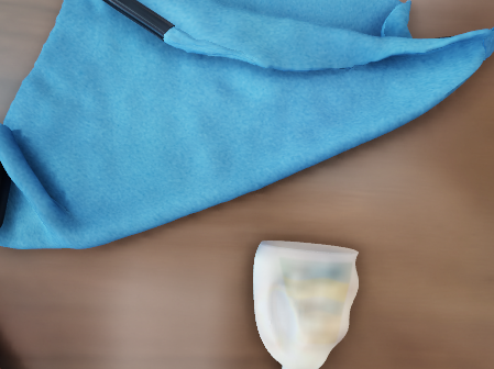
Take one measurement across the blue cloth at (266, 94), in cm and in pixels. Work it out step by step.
Actual span ≈ 25.4 cm
Endpoints: (16, 94), (451, 94)
Span in the image = 451 - 16 = 435 px
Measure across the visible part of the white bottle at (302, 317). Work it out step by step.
Actual span ≈ 5.7 cm
Endpoints: (255, 314), (348, 321)
Span in the image = √((348 - 255)² + (321 - 314)²) = 93 px
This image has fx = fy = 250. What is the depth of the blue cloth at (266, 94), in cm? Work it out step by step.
Distance = focal length · actual span / span in the image = 250 · 25.4 / 435 = 14.6 cm
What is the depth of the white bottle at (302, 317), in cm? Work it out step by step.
Distance = focal length · actual span / span in the image = 250 · 5.7 / 93 = 15.3 cm
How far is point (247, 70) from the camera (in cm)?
14.9
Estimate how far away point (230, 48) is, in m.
0.139
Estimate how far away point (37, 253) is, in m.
0.173
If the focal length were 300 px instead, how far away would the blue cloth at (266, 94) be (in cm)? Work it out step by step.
Distance = focal length · actual span / span in the image = 300 · 25.4 / 435 = 17.5 cm
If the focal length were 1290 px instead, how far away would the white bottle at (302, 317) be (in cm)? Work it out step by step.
Distance = focal length · actual span / span in the image = 1290 · 5.7 / 93 = 79.1 cm
